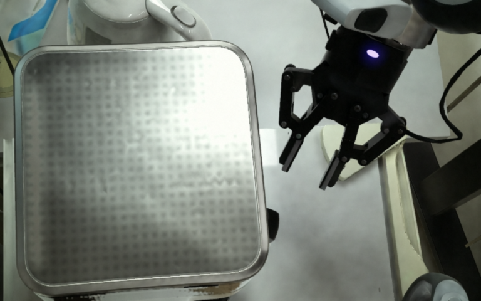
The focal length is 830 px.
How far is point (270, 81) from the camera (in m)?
1.227
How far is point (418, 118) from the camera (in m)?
1.238
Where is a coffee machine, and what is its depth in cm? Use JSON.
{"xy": [123, 221], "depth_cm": 65.2}
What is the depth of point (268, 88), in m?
1.224
